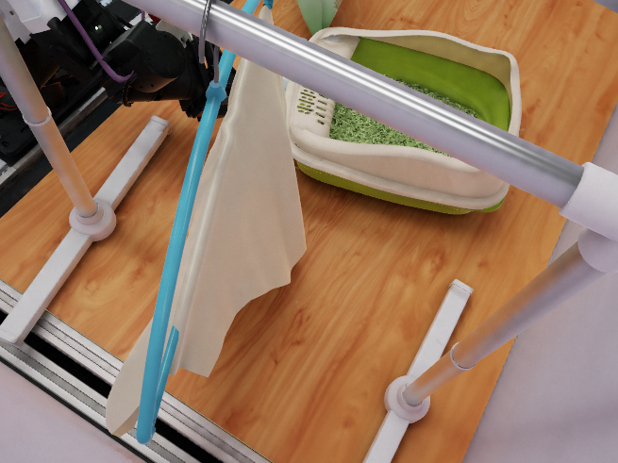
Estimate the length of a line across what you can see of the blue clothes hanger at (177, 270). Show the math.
Physical span ≈ 25.0 cm
Edges: (142, 444), (220, 59)
Span in pixels = √((220 − 142)² + (444 − 59)²) = 393 px
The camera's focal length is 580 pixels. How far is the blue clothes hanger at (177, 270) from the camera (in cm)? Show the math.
Depth = focal length × physical span / span in pixels = 580 × 25.0 / 393 = 36.9 cm
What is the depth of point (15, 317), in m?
0.720
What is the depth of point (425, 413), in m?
0.746
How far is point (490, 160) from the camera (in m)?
0.295
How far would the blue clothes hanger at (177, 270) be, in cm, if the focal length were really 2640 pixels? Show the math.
Depth = focal length × physical span / span in pixels = 2640 × 25.0 / 393 = 167.9 cm
